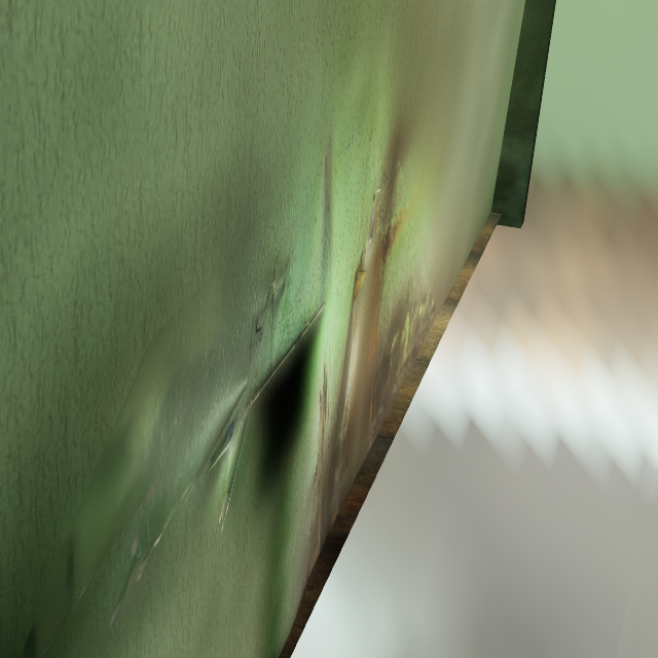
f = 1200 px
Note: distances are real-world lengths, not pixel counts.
Please compute the straight-line distance between the spot at pixel column 356, row 295 and the spot at pixel column 373, row 195. Use a full sentence. The straight-line distance between the spot at pixel column 356, row 295 and the spot at pixel column 373, row 195 is 0.25 metres.
What's the camera's distance to the spot at pixel column 373, row 195? Use a full sentence. The distance between the lens and the spot at pixel column 373, row 195 is 2.92 metres.
How far off is the spot at pixel column 356, row 295 from whoever took this picture? Use a full sentence. The distance between the lens and the spot at pixel column 356, row 295 is 2.93 metres.
